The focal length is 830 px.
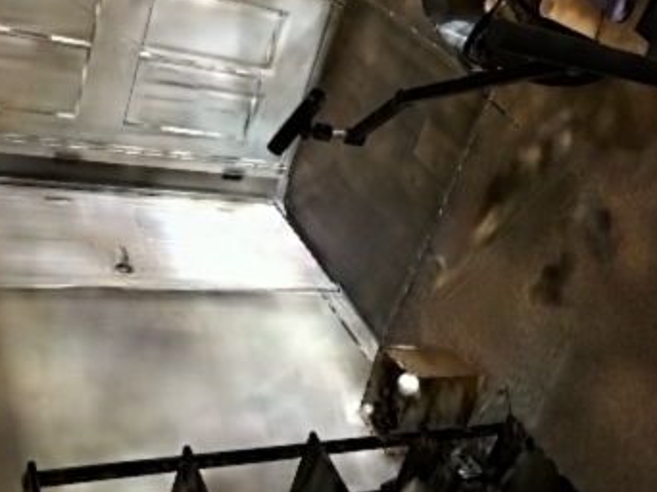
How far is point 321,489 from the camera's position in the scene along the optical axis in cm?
226.2

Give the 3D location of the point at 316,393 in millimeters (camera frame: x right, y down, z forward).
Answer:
(-36, 528, 3064)

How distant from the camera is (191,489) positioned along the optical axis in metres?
2.100

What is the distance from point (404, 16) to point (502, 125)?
840 millimetres

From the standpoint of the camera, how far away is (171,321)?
3213mm

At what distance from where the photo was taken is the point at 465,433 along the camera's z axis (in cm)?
255.9

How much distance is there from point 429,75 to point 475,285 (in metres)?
0.873

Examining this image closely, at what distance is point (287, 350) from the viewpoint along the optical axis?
325.4cm

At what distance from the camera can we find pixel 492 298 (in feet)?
9.298

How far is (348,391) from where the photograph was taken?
3.130 meters

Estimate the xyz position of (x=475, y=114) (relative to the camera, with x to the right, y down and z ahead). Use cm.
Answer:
(53.9, -47.9, 295.3)

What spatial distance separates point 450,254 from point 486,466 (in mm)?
759

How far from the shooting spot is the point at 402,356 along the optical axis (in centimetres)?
284.1

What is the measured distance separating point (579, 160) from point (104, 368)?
1692mm

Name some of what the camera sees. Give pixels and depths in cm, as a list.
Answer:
- open carton (448, 393): 280.3 cm
- tall shelves (510, 479): 265.4 cm
